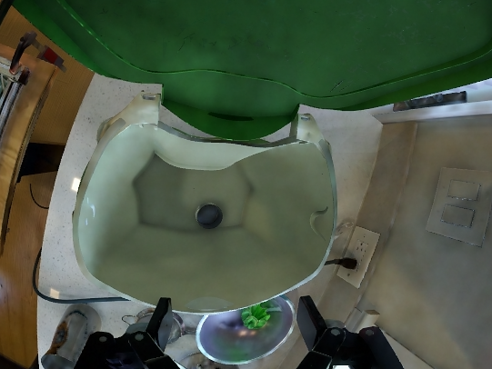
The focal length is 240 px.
- From the wrist camera view, is the point at 55,287 on the gripper's left side?
- Yes.
- What is the two-direction offset between the gripper axis and the point at 355,78?
- In the wrist camera view, aligning the jaws with the point at 355,78 takes a move of 92 mm right and 160 mm up.
- What is the separation between the fingertips and the point at 373,220?
- Straight-line range from the fingertips to the point at 373,220: 440 mm.
- Is moving up or moving down in the wrist cam view what aims the gripper at the point at 55,287?
- From the wrist cam's viewpoint, getting the tool on the point at 55,287 means going down.
